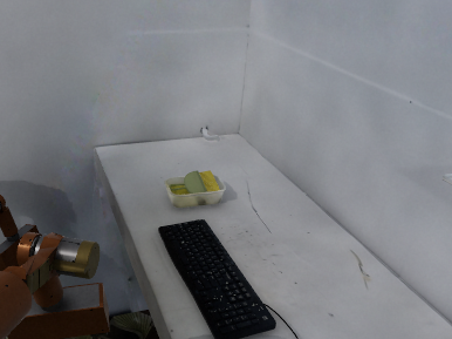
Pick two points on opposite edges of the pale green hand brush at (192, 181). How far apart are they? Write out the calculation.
Actual span ≈ 15.2 cm
Edges: (169, 184), (215, 179)
Span in the image = √((215 - 169)² + (184 - 179)²) = 46 px
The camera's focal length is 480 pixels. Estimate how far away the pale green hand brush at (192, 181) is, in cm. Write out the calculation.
Distance from the camera = focal length × actual span / span in the image = 480 × 15.2 / 46 = 158.6 cm
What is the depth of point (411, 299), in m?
1.136
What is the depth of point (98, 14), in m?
1.649
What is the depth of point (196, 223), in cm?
136.6
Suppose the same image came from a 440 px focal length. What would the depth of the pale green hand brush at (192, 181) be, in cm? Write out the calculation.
Distance from the camera = focal length × actual span / span in the image = 440 × 15.2 / 46 = 145.4 cm
